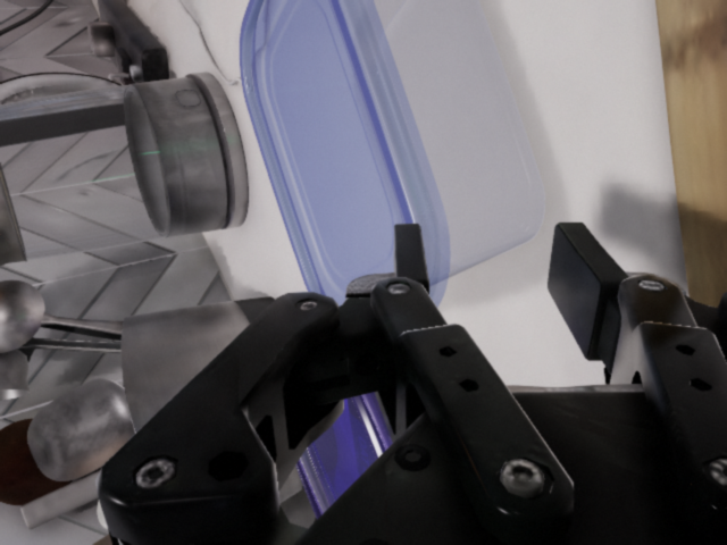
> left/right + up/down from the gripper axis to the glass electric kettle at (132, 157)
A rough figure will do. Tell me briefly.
Move 24 centimeters left and 7 centimeters down.
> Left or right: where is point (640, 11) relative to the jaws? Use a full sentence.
The lateral correction needed for point (640, 11) is to the right.
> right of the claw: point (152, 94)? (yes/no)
no
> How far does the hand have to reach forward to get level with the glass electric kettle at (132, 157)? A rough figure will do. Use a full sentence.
The fingertips would come level with the glass electric kettle at (132, 157) after a forward move of 33 centimeters.
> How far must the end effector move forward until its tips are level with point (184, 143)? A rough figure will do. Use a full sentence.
Only counting the approach direction, point (184, 143) is forward of the fingertip plane by 36 centimeters.
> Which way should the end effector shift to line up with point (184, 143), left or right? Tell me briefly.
Point (184, 143) lies to the gripper's left.
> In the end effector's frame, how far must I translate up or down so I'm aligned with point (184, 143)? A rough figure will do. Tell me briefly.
Move the gripper 6 centimeters down.
